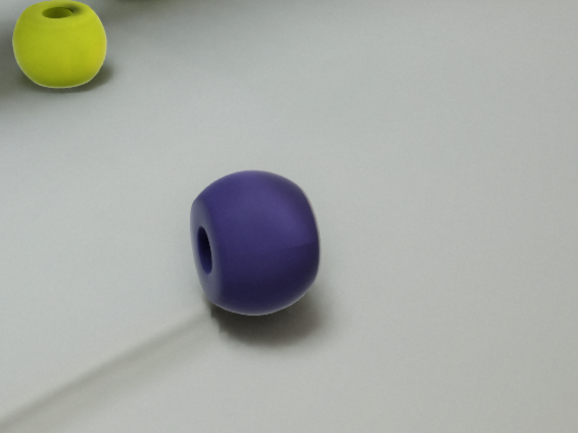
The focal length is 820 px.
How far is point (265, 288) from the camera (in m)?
0.151
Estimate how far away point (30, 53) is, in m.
0.242
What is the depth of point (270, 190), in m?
0.152
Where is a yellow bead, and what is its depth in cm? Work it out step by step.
Position in the image: (68, 26)
Edges: (12, 43), (105, 43)
Apparent span = 105 - 12 = 93 px
Physical span ≈ 2.8 cm
Distance from the camera = focal length · physical span / apparent span = 820 · 2.8 / 93 = 24.7 cm
